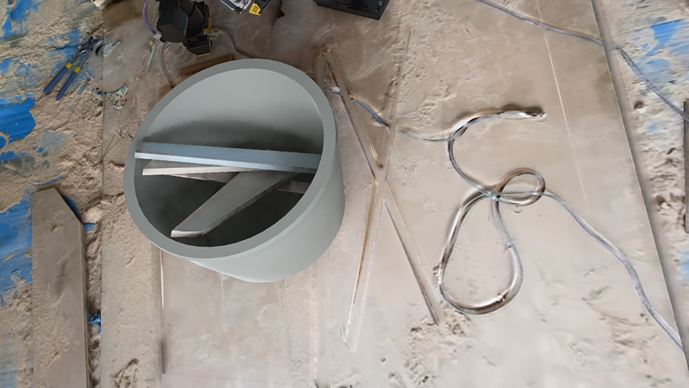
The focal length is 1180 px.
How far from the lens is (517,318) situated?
94.61 inches

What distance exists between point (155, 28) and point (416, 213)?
0.954m

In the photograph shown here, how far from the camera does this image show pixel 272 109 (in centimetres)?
262.4

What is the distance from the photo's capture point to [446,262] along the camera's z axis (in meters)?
2.513

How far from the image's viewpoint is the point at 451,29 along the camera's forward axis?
2798 millimetres

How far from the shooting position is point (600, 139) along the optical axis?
2.537 m

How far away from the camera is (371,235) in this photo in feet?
8.531

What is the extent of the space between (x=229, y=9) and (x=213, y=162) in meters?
0.327

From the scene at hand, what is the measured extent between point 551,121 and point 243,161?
0.680 metres

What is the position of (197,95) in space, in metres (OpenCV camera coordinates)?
(-0.319, -0.214, 2.569)

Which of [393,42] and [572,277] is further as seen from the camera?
[393,42]

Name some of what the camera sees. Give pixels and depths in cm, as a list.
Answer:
- pale blue-grey plank (301, 166): 256.2 cm
- grey angled offcut (235, 192): 249.6 cm
- blue handled pliers (87, 44): 315.9 cm
- angled wooden offcut (62, 348): 269.8 cm

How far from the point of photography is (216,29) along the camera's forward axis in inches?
119.22

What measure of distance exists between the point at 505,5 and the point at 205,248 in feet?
3.169

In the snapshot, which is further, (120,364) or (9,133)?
(9,133)

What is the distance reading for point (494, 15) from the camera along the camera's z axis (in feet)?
9.113

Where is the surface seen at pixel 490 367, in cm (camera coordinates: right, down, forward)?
(29.3, 34.7, 237.2)
